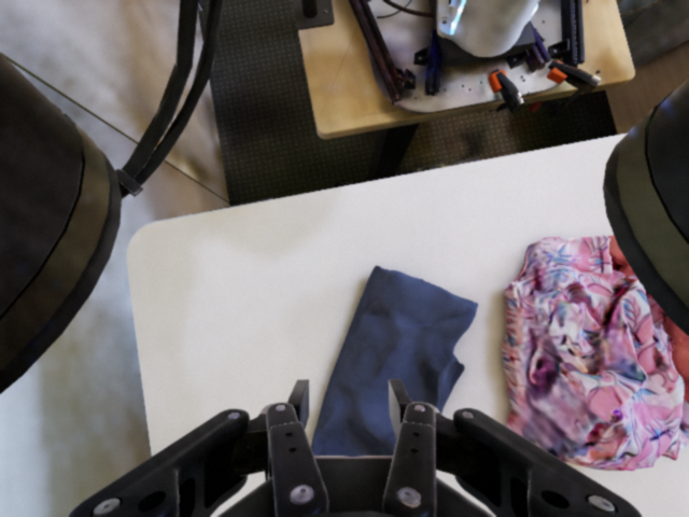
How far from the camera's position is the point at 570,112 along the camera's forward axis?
1334 mm

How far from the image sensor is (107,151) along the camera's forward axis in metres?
0.615

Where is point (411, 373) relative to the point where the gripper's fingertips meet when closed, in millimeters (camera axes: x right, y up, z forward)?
(76, -52, 154)

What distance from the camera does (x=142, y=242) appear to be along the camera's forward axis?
35.7cm

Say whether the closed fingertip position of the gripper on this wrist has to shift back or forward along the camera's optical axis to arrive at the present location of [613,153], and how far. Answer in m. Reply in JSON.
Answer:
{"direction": "back", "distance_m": 0.143}

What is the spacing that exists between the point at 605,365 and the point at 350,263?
295mm

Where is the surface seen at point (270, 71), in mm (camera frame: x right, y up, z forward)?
(-367, 929, 1354)

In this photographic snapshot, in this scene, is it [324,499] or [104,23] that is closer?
[324,499]

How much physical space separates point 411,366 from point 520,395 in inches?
5.07

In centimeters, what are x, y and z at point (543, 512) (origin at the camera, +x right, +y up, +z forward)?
(4.9, -6.2, 6.7)

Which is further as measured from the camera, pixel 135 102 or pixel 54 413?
pixel 135 102

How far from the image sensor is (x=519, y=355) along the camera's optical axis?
1.013 feet

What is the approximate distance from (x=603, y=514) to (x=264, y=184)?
1.387m

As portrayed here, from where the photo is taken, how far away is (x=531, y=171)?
0.363m

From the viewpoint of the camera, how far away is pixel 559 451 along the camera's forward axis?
282mm

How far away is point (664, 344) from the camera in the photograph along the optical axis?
297 mm

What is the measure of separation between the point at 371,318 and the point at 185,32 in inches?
11.12

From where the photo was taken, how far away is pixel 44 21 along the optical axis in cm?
52.3

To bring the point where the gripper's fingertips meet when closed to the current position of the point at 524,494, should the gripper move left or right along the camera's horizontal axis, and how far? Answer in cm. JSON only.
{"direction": "right", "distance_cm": 5.7}

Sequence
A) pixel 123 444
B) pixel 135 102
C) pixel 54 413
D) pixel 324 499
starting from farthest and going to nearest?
pixel 135 102 > pixel 123 444 > pixel 54 413 > pixel 324 499

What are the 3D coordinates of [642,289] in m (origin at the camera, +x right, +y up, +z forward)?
(0.322, -0.033, 0.294)

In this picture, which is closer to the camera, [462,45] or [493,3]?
[493,3]

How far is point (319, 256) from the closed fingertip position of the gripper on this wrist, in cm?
21.1

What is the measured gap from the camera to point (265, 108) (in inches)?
52.75

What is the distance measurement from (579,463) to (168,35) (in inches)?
61.03

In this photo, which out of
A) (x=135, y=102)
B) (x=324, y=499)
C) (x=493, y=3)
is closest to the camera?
(x=324, y=499)

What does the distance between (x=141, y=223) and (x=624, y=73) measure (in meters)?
1.148
